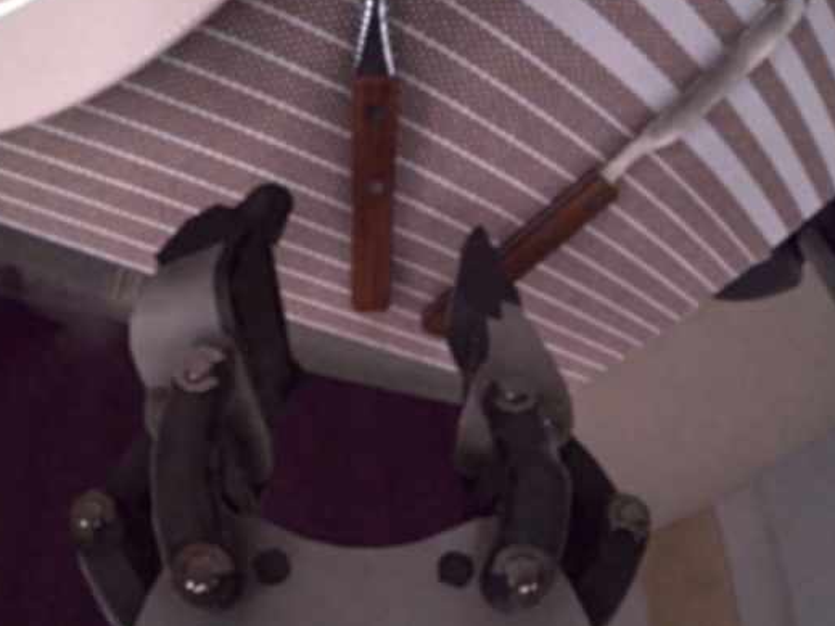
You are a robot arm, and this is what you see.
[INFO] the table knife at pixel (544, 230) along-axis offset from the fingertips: 0.032 metres
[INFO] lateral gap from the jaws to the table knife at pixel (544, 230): 0.060 metres right
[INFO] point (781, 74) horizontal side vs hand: right
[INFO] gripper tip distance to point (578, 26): 0.087 metres
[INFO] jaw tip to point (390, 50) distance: 0.053 metres
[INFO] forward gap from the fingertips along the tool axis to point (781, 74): 0.044 metres
